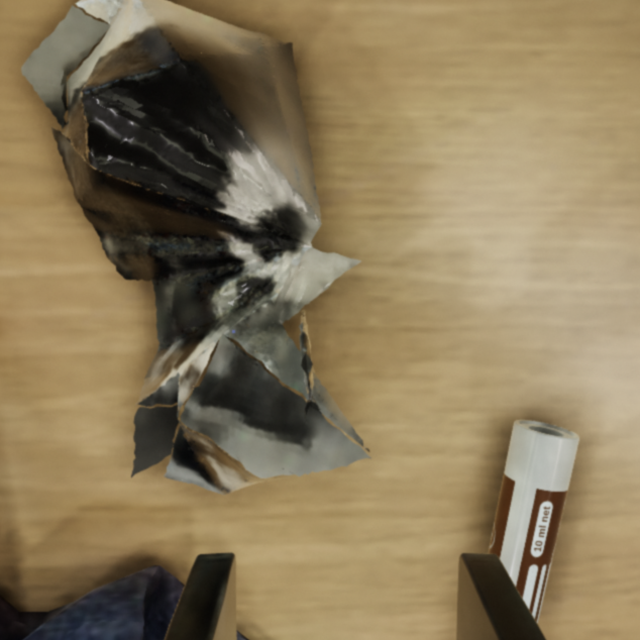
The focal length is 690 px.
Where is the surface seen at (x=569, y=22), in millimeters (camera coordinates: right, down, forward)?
(70, -84, 195)

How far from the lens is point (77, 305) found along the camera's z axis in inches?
7.89

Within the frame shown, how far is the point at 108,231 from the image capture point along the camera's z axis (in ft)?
0.636

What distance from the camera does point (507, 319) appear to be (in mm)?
204

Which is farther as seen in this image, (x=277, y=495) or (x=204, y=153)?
(x=277, y=495)

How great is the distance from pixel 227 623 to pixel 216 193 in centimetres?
9.3

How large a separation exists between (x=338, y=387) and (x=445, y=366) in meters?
0.032

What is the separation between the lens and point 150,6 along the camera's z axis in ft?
0.555

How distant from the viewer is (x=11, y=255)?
7.81 inches

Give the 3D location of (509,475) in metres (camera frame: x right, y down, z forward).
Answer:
(0.054, 0.044, 0.197)

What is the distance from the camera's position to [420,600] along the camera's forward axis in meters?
0.213

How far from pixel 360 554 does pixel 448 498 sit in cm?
3.2

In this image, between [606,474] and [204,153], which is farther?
[606,474]

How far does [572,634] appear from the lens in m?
0.215

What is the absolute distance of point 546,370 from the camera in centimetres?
20.6

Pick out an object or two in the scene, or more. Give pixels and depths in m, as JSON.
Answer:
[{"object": "brown white marker", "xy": [529, 525], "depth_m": 0.192}]

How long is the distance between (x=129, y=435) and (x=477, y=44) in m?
0.151

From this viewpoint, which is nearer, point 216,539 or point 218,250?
point 218,250
